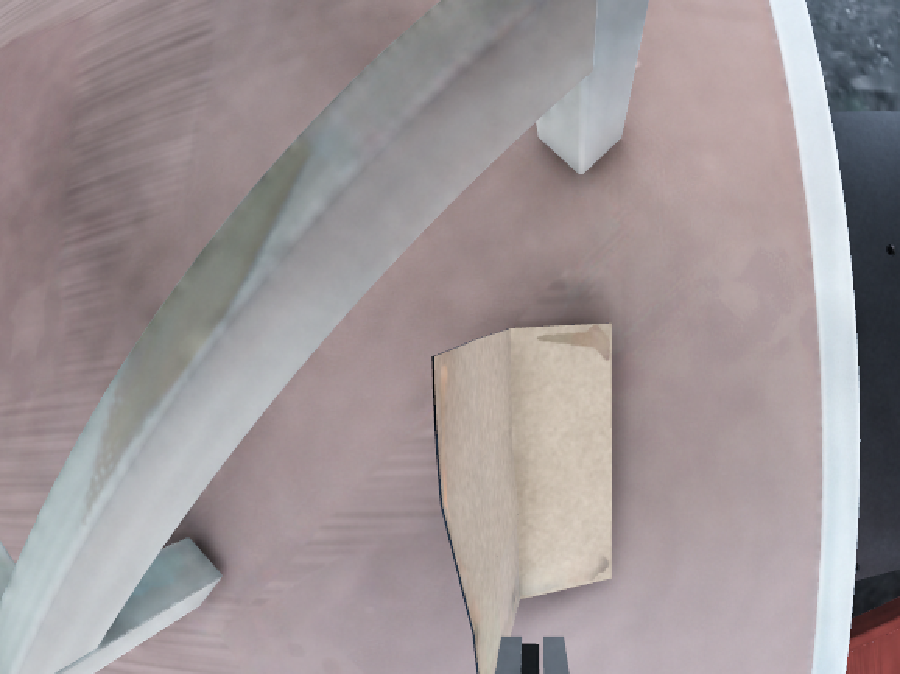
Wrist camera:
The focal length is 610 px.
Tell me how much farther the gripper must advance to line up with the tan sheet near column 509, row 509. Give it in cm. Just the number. 10.2
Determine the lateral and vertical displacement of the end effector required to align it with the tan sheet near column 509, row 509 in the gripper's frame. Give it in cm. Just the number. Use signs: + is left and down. (0.9, 1.8)
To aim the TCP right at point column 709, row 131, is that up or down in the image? up
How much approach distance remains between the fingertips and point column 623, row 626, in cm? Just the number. 12.3
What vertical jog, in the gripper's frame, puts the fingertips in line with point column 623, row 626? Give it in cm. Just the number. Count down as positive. 9.0
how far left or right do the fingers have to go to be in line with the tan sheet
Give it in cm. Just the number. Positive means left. 0.9
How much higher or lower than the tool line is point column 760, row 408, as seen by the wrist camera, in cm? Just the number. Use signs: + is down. -0.7
